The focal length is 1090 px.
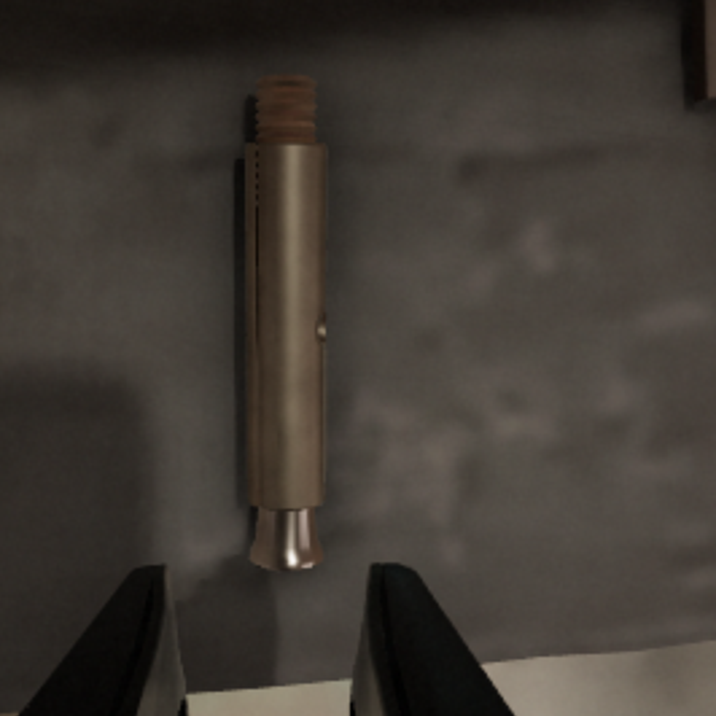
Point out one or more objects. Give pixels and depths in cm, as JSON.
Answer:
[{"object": "bolt", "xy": [292, 302], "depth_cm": 12.9}]

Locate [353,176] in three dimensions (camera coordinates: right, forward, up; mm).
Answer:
(-1, 138, 23)

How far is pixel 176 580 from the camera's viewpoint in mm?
143

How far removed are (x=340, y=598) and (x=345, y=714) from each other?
97 mm

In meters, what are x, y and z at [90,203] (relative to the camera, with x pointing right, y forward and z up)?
(-0.033, 0.135, 0.019)

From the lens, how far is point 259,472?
0.13 m

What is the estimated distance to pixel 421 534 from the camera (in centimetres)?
14.5

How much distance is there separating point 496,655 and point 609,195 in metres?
0.06

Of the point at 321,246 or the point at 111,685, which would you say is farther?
the point at 321,246

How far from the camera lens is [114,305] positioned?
0.14m

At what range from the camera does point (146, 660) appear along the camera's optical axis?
0.258 feet

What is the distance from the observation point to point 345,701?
0.23 meters

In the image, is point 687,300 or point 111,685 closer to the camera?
point 111,685

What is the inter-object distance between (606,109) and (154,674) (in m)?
0.09

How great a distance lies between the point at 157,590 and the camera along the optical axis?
91 millimetres

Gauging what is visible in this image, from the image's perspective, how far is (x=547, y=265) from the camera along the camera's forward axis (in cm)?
14.1

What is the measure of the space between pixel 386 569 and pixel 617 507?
0.06 metres
